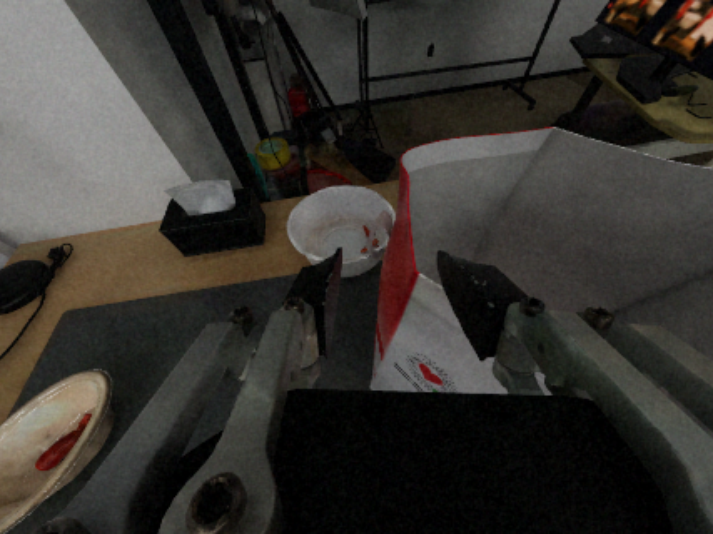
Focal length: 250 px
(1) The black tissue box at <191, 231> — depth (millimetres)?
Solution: Roughly 575 mm
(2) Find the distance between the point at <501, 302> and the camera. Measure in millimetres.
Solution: Roughly 73 mm
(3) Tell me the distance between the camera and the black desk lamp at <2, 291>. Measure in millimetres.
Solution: Roughly 576 mm
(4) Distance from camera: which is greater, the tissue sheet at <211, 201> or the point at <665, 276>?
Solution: The tissue sheet at <211, 201>
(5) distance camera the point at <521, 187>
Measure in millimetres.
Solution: Roughly 311 mm
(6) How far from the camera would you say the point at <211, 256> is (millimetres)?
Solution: Roughly 638 mm
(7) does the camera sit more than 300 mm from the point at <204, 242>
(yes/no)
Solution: Yes
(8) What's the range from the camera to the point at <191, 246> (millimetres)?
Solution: Roughly 614 mm
